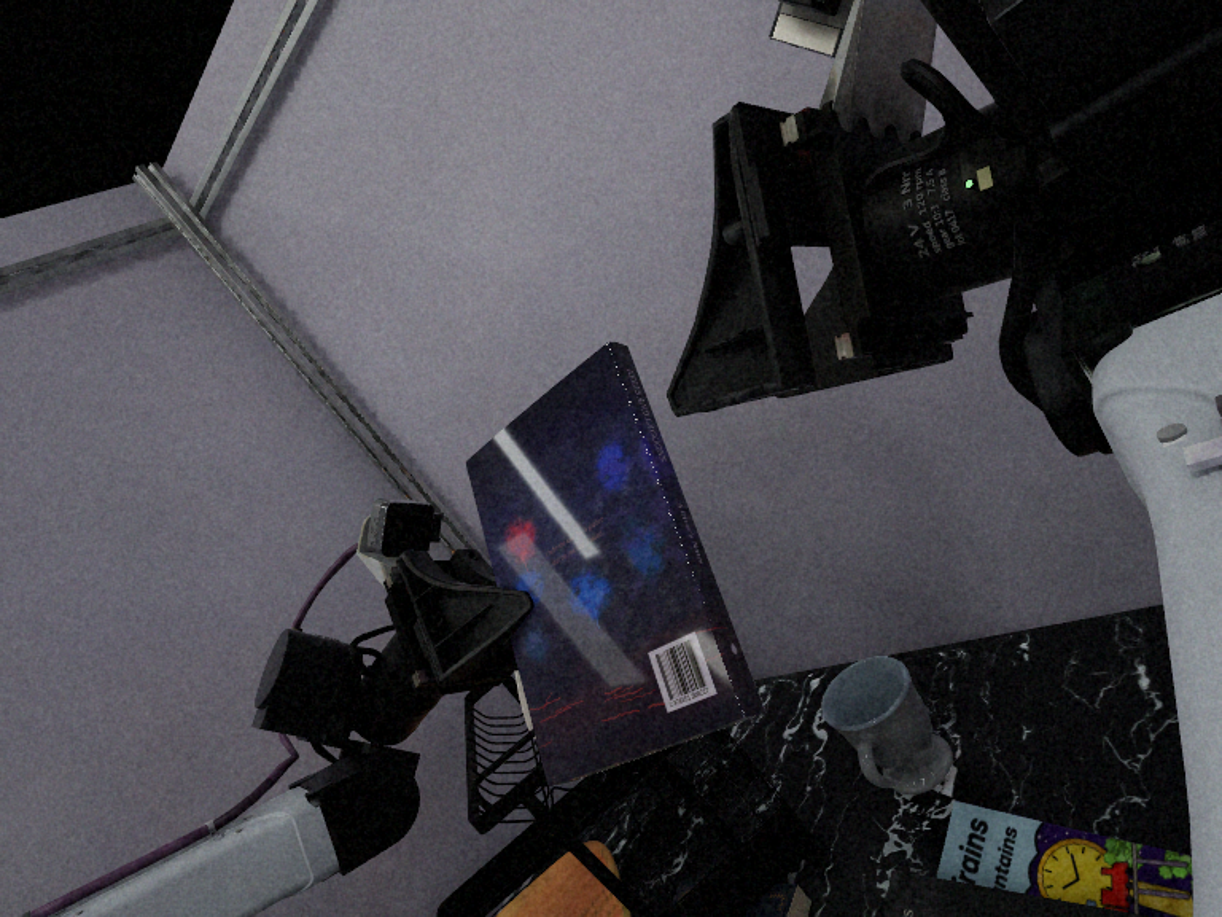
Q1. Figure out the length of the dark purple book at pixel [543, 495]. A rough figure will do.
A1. 22 centimetres.

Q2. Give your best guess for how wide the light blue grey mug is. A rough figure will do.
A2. 7 centimetres.

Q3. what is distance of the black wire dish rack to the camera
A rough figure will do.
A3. 87 centimetres.

